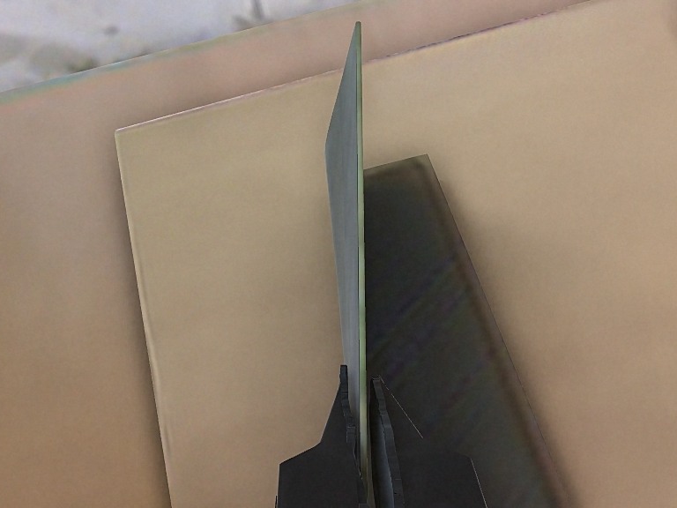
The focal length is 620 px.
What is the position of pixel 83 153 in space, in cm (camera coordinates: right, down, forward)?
(-9.6, -3.8, 22.9)

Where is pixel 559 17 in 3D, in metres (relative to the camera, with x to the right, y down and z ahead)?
(0.076, -0.082, 0.216)

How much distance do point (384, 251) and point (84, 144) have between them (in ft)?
0.42

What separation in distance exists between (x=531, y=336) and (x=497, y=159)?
57 mm

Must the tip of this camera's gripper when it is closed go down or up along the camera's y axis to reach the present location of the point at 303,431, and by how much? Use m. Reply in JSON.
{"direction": "down", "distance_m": 0.024}

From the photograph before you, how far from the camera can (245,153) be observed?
0.667 ft

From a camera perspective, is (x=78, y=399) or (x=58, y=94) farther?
(x=58, y=94)

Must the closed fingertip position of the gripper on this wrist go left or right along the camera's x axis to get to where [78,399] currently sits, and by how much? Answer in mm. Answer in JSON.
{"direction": "left", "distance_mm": 87}

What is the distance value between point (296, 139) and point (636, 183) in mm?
106

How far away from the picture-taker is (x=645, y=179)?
19.1 cm

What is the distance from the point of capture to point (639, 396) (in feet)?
0.55

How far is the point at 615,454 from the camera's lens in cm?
16.3

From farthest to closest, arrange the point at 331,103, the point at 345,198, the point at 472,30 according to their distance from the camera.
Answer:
the point at 472,30 → the point at 331,103 → the point at 345,198

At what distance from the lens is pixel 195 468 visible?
0.550ft

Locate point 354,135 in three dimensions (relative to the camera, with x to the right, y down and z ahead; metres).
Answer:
(0.003, -0.024, 0.125)

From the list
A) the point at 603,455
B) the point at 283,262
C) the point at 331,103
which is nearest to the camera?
the point at 603,455

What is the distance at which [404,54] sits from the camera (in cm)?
21.4

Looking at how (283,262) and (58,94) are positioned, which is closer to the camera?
(283,262)

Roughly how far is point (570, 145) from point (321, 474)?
14.7cm

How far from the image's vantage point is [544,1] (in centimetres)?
24.2

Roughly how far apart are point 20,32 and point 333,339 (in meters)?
0.21

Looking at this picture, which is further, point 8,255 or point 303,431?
point 8,255

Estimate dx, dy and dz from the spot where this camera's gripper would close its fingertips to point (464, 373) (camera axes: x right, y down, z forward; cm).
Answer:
(2.9, 0.6, 3.0)

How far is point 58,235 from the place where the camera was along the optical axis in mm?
217

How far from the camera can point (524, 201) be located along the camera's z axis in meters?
0.19

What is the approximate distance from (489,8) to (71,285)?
7.36 inches

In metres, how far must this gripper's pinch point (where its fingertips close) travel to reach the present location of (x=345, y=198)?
0.04
